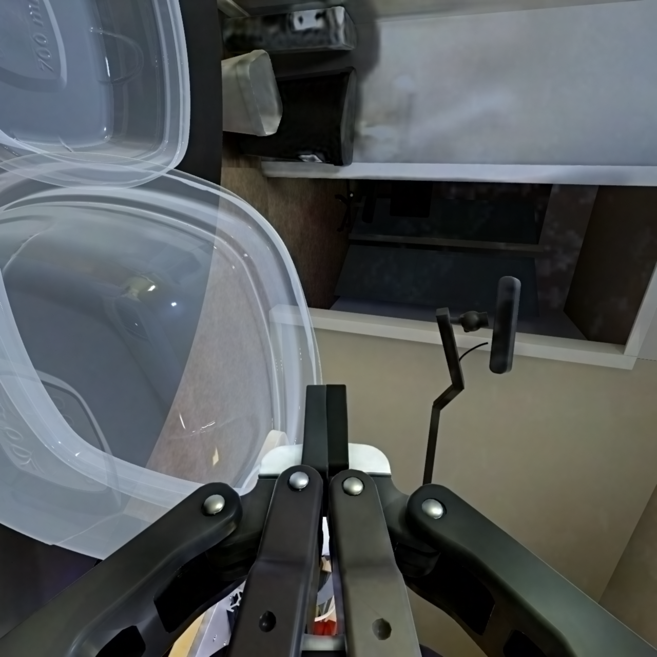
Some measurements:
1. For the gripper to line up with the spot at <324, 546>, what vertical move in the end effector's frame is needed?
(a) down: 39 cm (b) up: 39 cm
a
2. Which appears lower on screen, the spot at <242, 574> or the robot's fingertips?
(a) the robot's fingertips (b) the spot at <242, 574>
b
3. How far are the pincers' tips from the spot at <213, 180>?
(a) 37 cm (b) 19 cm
a
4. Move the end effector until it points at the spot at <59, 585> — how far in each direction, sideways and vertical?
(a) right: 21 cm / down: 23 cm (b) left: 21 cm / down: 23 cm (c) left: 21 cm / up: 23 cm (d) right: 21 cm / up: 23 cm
b
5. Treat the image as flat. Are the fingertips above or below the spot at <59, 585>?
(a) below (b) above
b
